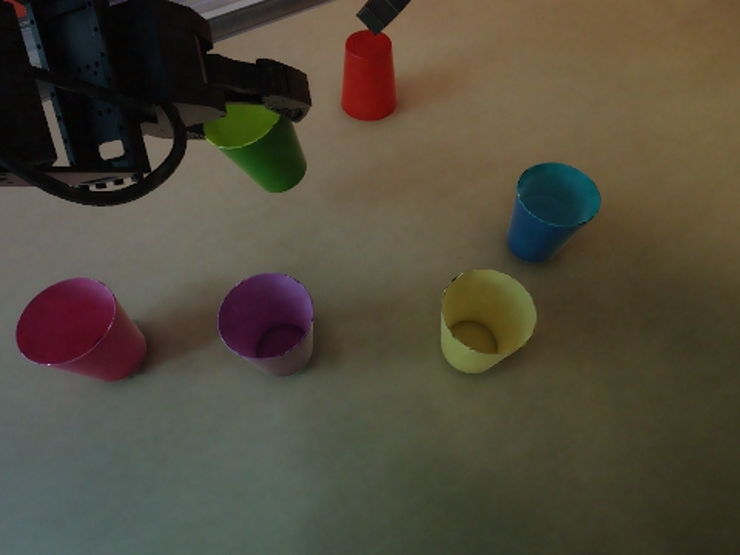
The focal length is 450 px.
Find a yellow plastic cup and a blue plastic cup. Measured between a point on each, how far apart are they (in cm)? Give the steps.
Yellow plastic cup: pixel (483, 302), depth ≈ 41.9 cm
Blue plastic cup: pixel (555, 188), depth ≈ 46.2 cm
Difference in the image plane ≈ 14.2 cm
Depth difference = 46.2 − 41.9 = 4.3 cm
Total distance = √(difference in the image plane² + depth difference²) = √(14.2² + 4.3²) = 14.8 cm
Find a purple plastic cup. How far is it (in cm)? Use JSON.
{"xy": [267, 341], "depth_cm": 43.6}
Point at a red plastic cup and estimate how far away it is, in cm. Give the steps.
Location: (364, 50)
Edges: (342, 75), (394, 75)
Span in the image = 394 − 342 = 52 px
Actual span ≈ 6.3 cm
Depth = focal length × actual span ÷ span in the image = 450 × 6.3 ÷ 52 = 54.5 cm
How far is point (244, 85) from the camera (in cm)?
29.8
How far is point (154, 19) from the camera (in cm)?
23.5
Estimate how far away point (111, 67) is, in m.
0.231
